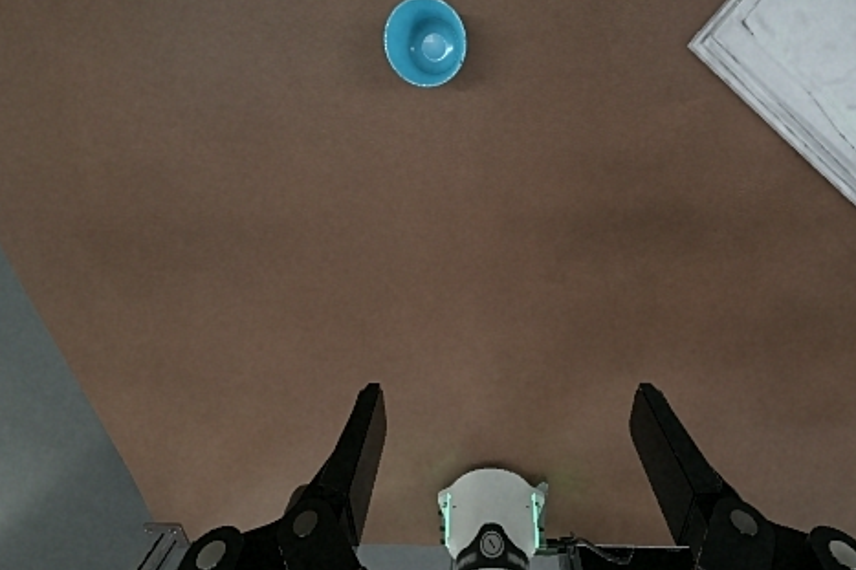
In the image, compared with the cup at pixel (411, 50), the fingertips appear lower.
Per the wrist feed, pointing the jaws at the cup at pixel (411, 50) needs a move up.
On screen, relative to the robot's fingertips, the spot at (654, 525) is lower.
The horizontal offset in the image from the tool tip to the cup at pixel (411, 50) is 82 millimetres to the left.
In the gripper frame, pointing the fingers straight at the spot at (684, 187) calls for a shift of 250 millimetres to the right and 31 millimetres down.
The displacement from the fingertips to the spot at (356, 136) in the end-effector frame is 156 millimetres to the left, 32 millimetres up and 362 millimetres forward.
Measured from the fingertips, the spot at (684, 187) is 438 millimetres away.
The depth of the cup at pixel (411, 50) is 426 millimetres.
